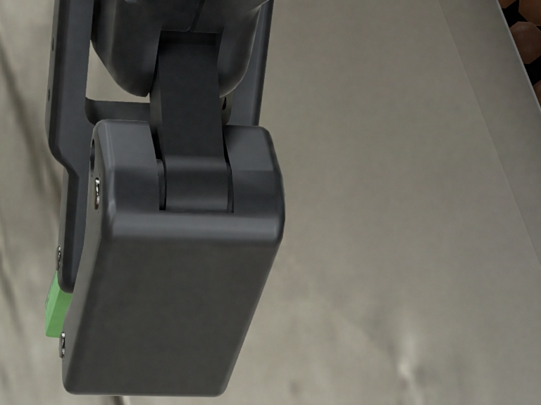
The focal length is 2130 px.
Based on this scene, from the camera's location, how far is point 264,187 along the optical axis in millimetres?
313

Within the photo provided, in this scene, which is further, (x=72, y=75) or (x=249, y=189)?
(x=72, y=75)

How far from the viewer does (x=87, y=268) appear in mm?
323

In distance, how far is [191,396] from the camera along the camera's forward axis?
0.354 meters

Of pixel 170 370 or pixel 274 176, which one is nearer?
pixel 274 176

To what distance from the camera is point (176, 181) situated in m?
0.310

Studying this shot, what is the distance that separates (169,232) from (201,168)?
0.011 metres

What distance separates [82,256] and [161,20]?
40 mm

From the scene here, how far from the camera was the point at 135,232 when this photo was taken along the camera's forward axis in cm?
30.8

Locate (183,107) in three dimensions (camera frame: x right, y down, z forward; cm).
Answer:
(-1.3, -1.4, 31.9)

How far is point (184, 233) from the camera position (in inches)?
12.19

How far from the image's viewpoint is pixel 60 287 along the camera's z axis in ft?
1.200

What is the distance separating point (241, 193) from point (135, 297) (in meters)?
0.026

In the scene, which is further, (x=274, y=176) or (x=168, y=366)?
(x=168, y=366)

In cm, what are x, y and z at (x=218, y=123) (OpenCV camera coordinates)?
(-0.8, -1.2, 31.8)

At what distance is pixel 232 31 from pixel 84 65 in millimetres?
35

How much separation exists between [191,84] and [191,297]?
32mm

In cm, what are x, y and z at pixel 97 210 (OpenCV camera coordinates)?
(-2.5, 0.1, 31.3)

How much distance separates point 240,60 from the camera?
0.326 metres

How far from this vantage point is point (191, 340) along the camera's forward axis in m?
0.337

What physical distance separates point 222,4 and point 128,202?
0.033 meters
